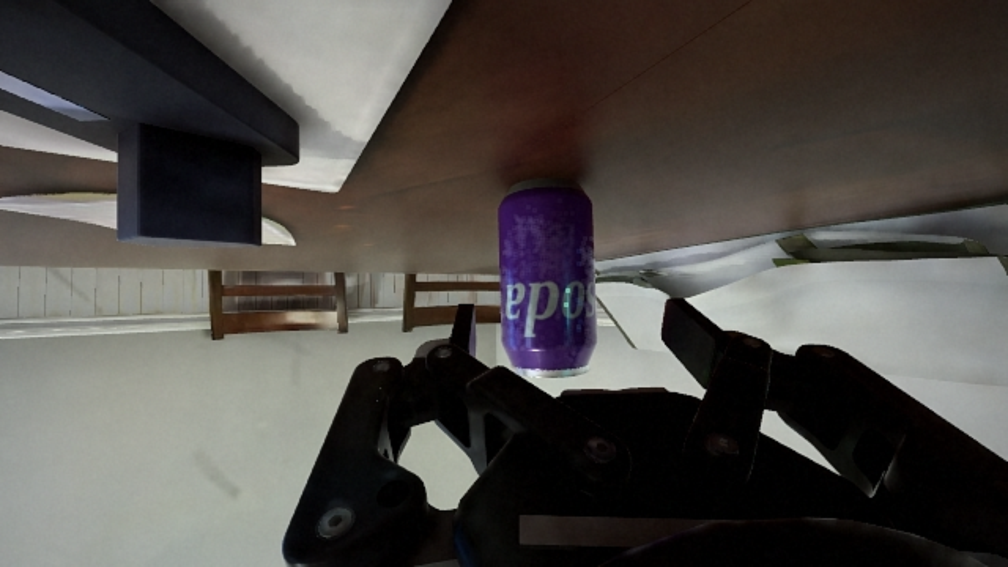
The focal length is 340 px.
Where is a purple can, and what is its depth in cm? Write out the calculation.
Location: (564, 262)
Endpoints: (544, 178), (550, 377)
Apparent span = √((550 − 544)² + (377 − 178)²) = 199 px
Physical span ≈ 12.4 cm
Distance from the camera = focal length × physical span / apparent span = 340 × 12.4 / 199 = 21.2 cm
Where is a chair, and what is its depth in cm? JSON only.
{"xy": [277, 322], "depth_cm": 124.7}
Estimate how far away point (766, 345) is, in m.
0.111
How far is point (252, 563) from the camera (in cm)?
124.4
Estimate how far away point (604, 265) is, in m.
0.711
